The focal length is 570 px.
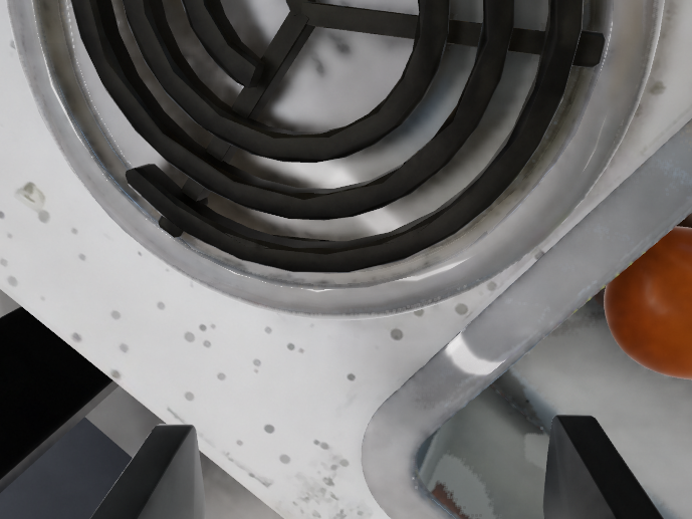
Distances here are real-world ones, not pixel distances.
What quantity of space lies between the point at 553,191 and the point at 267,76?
62 mm

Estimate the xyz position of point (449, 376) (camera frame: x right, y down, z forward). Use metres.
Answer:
(0.026, 0.029, 0.142)

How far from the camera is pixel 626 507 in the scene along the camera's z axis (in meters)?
0.076

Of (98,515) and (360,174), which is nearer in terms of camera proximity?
(98,515)

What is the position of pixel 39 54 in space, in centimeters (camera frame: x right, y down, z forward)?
(-6.4, -4.3, 12.6)

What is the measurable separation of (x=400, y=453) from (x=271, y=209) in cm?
7.5

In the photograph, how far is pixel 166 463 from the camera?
0.093 metres

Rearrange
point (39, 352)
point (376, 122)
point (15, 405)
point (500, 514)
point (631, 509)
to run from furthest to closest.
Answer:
point (39, 352) → point (15, 405) → point (500, 514) → point (376, 122) → point (631, 509)

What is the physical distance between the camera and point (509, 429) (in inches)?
7.88

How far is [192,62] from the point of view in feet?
0.411

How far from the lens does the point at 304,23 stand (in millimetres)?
111

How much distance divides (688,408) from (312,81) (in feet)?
0.579

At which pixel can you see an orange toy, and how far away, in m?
(653, 304), 0.159 m

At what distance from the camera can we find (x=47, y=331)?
1.310 feet

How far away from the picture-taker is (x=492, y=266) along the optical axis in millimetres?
121

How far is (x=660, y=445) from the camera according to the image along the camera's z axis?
0.674ft

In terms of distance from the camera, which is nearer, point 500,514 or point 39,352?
point 500,514

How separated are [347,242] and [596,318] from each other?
11.6 centimetres
